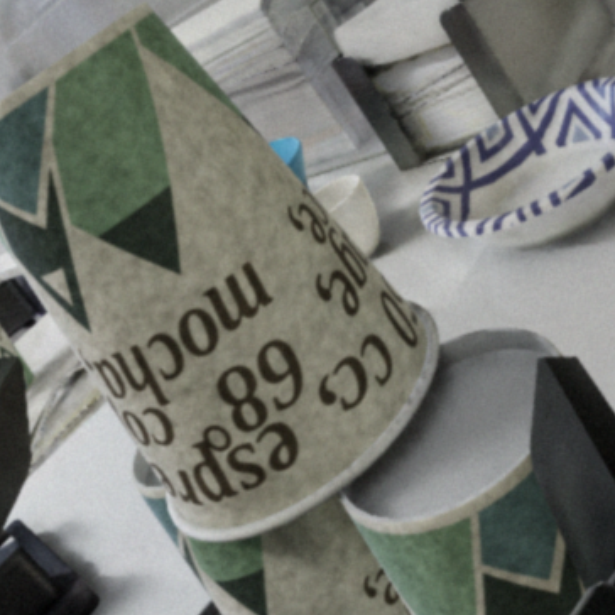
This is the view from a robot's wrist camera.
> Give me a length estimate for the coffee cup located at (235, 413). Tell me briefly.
I'd put the coffee cup located at (235, 413) at 4.5 inches.
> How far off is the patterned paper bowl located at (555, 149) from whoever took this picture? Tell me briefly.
Maybe 21.8 inches.
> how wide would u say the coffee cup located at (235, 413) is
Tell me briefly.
Around 2.7 inches, I'd say.
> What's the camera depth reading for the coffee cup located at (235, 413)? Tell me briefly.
Estimated at 7.6 inches.
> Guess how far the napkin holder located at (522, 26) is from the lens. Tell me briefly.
Estimated at 24.7 inches.
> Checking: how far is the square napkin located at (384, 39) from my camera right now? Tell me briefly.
The depth is 25.9 inches.
